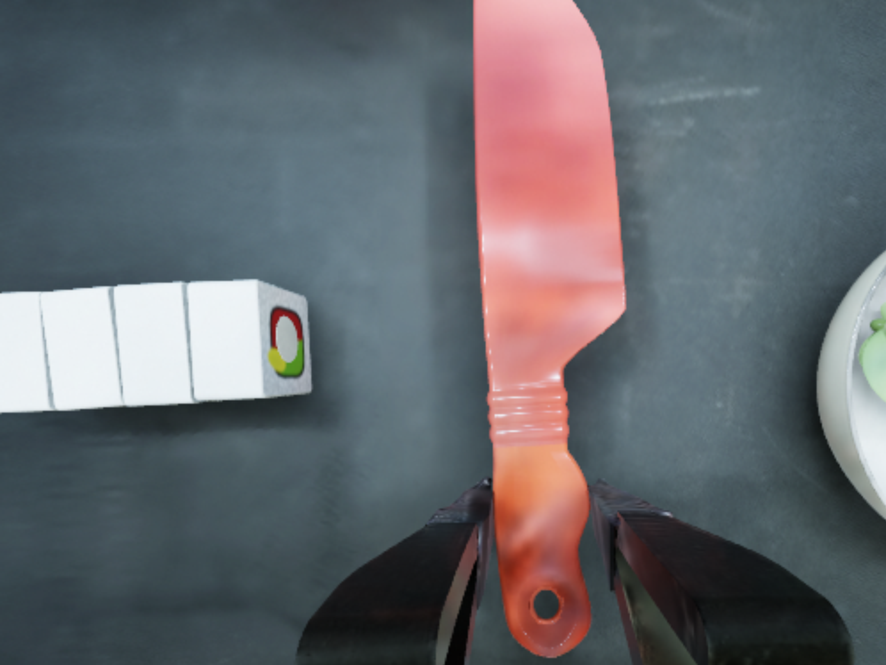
Q: If you measured the white block at (82, 376) with a tape, what would you get along its longest side?
A: 37 mm
Q: At what distance from the camera does the white block at (82, 376) appear?
A: 150 mm
Q: How wide is the white block at (82, 376) where the fingers would close on it?
A: 22 mm
Q: What's the depth of the red toy knife in this frame?
A: 138 mm
